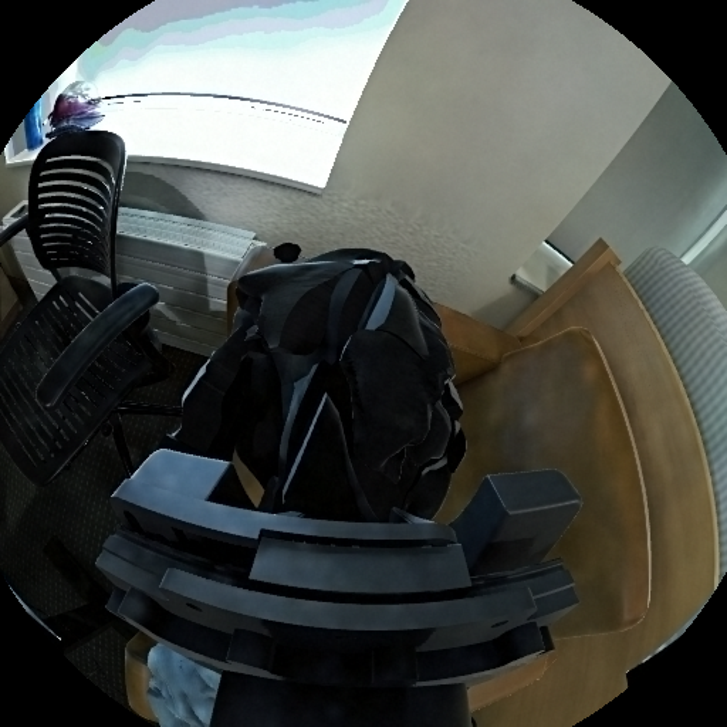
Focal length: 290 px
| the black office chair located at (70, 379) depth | 22.8 centimeters |
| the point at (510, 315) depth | 81.8 centimeters |
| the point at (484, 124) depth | 38.7 centimeters |
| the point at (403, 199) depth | 55.7 centimeters |
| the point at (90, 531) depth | 52.9 centimeters |
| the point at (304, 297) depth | 19.0 centimeters |
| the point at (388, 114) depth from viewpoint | 40.0 centimeters |
